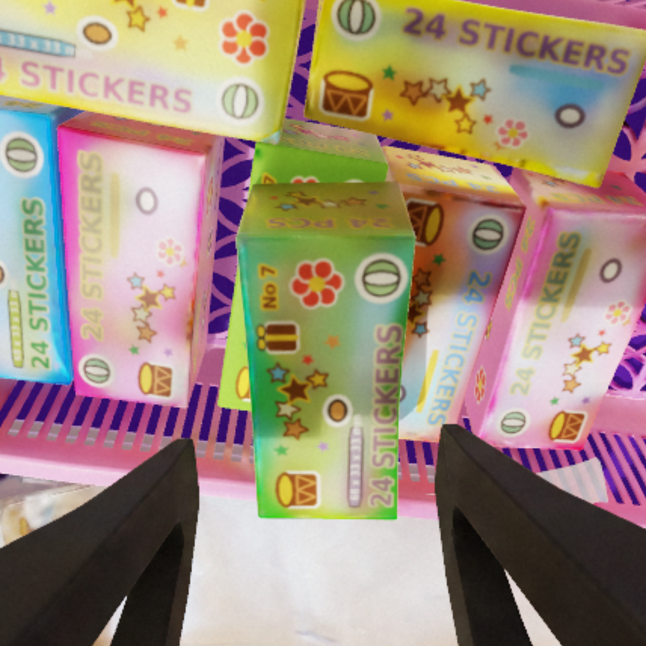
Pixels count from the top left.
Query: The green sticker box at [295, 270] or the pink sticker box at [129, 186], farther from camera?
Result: The pink sticker box
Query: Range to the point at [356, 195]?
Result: 5.2 inches
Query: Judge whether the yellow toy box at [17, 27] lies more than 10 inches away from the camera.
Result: No
